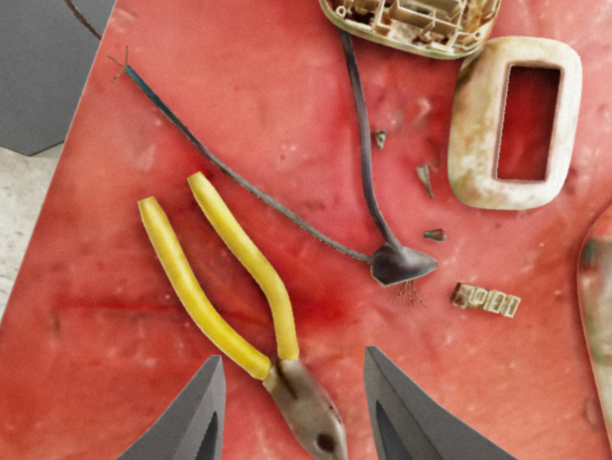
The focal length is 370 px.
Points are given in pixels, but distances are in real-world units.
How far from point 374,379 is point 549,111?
7.07 inches

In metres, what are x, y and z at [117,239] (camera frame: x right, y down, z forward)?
(-0.094, 0.005, 0.180)

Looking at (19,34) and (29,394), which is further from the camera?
(19,34)

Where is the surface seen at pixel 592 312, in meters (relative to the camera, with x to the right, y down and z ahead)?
(0.157, 0.046, 0.201)

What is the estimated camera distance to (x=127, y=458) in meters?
0.063

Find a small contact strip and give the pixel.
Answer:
(509, 306)

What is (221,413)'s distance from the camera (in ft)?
0.332

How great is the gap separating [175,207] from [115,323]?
0.068m

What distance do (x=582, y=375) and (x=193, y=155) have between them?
262 millimetres

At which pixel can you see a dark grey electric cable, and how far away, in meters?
[385,259], 0.190 meters

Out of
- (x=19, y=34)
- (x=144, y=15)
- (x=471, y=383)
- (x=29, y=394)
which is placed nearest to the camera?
(x=144, y=15)

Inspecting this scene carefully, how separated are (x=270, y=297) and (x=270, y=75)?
0.356ft

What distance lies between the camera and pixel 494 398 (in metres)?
0.221

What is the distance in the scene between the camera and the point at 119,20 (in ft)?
0.543

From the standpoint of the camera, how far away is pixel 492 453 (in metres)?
0.061

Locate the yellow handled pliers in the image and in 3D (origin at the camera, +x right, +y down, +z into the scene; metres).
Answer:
[304, 416], at (-0.001, 0.101, 0.196)

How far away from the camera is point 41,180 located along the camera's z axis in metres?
0.759

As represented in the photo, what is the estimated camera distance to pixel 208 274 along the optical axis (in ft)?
0.618

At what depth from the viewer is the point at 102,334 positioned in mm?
187

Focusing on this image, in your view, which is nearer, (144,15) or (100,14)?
(144,15)
